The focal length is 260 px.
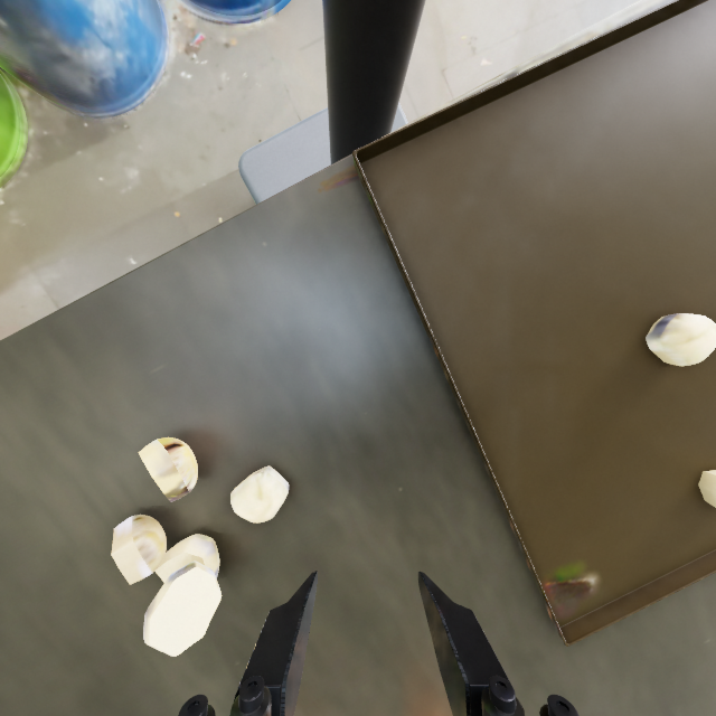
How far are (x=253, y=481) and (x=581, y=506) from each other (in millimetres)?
287

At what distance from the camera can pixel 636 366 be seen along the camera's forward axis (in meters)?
0.22

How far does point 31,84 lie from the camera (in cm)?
85.1

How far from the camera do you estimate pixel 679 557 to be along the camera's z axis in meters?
0.25

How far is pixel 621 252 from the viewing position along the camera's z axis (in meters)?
0.21

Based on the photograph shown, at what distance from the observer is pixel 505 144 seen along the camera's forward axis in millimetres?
196

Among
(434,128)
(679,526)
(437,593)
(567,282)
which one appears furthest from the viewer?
(679,526)

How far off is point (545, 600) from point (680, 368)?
0.24 m

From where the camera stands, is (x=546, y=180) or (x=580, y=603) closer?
(x=546, y=180)

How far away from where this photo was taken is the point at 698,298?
22.0cm

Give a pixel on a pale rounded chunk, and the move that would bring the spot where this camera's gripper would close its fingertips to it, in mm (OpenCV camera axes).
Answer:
(250, 499), offset (-84, -6, 60)

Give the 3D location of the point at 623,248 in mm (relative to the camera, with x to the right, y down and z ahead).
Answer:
(216, -89, 211)

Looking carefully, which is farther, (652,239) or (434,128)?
(652,239)

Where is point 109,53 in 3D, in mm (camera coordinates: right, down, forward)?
(-787, -963, 821)

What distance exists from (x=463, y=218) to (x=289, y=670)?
255 millimetres

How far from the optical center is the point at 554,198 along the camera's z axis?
0.20m

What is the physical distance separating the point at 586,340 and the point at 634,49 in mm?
218

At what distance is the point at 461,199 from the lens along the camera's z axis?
0.20 metres
